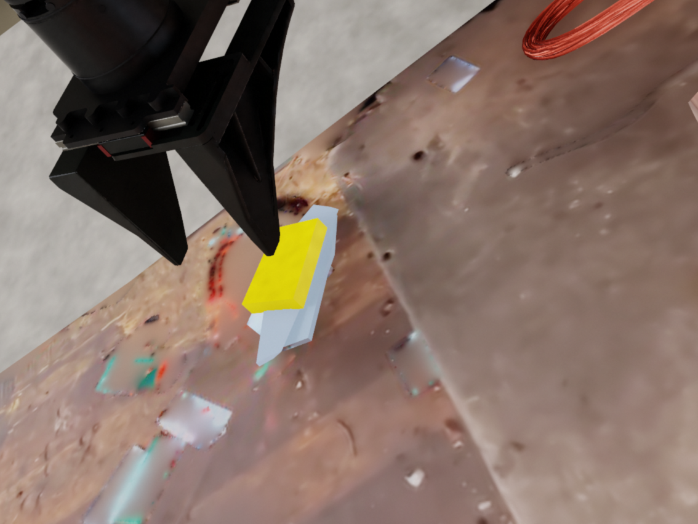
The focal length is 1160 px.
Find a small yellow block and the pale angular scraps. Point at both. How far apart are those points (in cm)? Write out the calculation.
Small yellow block: at (290, 266), depth ~ 60.4 cm
Pale angular scraps: at (264, 322), depth ~ 60.0 cm
Difference in the image plane ~ 3.2 cm
Depth difference = 60.4 - 60.0 = 0.4 cm
Distance = sqrt(difference in the image plane**2 + depth difference**2) = sqrt(3.2**2 + 0.4**2) = 3.2 cm
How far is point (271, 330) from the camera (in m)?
0.59
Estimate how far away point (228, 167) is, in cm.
50.5
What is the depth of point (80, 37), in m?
0.50
